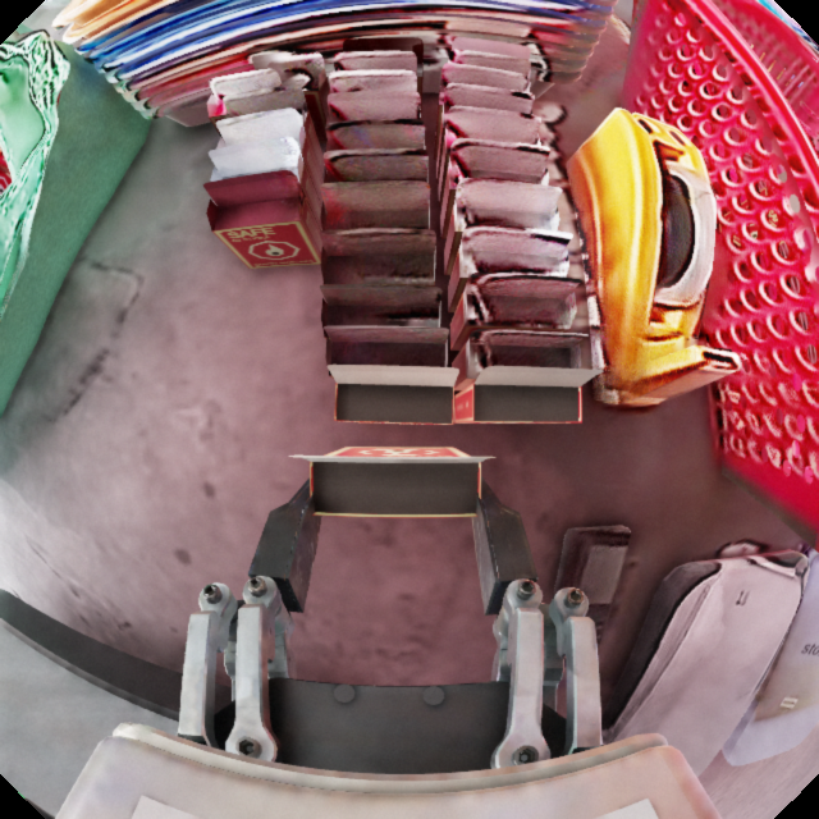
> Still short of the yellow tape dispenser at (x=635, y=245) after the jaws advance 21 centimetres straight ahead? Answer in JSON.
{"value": false}
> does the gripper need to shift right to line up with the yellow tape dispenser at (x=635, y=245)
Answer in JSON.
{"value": true}
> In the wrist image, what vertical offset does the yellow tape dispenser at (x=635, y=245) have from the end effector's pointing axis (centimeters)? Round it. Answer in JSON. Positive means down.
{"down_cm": -9}
